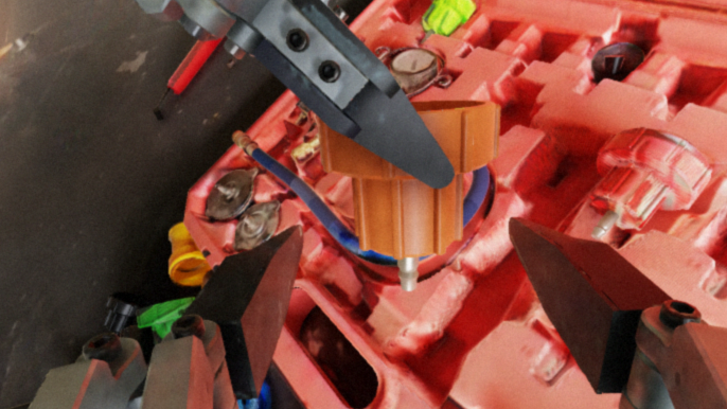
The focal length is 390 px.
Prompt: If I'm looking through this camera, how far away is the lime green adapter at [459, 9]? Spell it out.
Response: four hundred fifty-four millimetres

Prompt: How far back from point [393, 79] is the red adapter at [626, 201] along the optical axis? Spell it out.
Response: one hundred sixty-two millimetres

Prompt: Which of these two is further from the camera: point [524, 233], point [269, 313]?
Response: point [524, 233]

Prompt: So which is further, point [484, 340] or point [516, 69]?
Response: point [516, 69]

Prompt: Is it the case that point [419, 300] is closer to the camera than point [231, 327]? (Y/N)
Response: N

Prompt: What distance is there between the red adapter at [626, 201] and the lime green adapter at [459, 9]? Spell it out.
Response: three hundred six millimetres

